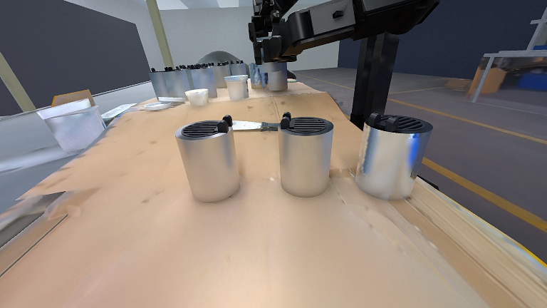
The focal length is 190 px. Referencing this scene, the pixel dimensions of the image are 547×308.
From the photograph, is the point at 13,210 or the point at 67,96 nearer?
the point at 13,210

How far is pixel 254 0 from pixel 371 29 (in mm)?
458

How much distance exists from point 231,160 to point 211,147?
0.043 m

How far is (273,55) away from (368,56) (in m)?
0.544

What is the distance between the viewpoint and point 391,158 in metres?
0.258

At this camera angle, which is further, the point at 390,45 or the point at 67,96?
the point at 390,45

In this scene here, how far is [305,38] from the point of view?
0.463 m

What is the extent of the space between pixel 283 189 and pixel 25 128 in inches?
46.60

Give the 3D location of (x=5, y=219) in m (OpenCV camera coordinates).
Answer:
(-0.435, 0.107, 0.309)

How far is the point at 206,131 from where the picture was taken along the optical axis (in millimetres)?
276

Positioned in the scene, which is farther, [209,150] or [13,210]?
[13,210]

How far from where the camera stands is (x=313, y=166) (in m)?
0.278

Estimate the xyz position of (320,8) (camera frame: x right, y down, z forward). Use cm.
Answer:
(11.1, -33.8, 44.5)

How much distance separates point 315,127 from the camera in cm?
27.6

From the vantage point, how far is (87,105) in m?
0.546

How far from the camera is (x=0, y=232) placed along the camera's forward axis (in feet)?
0.934

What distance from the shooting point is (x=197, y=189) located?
296 mm

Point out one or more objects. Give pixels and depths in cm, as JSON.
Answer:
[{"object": "shiny silver cylinder", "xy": [382, 139], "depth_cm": 25.6}, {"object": "white paste tub", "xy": [237, 90], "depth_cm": 67.3}, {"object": "small white tub", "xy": [194, 98], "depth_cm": 64.2}, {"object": "open white box", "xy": [86, 123], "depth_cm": 54.3}]
